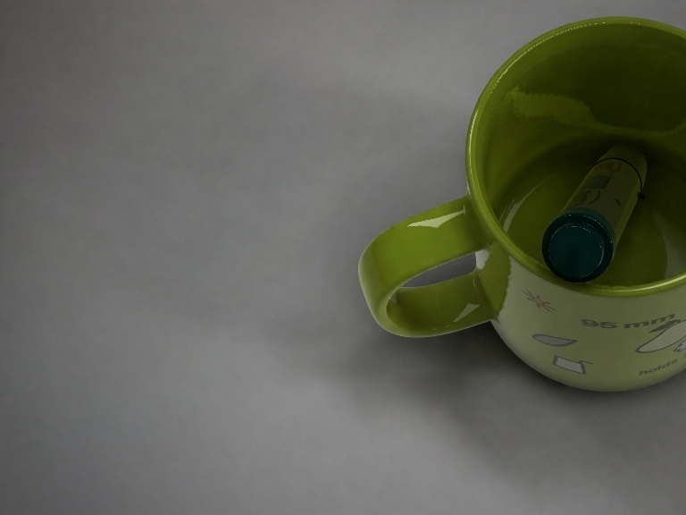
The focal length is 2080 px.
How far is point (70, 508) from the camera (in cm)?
65.2
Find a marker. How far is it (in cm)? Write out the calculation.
Position in the image: (598, 228)
Opposite edges: (564, 206), (621, 234)
Span in pixels = sqrt((621 - 564)**2 + (234 - 206)**2) = 64 px
True span ~ 1.8 cm
Distance = focal length * true span / span in pixels = 2080 * 1.8 / 64 = 58.5 cm
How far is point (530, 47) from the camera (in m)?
0.594
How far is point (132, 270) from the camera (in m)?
0.678
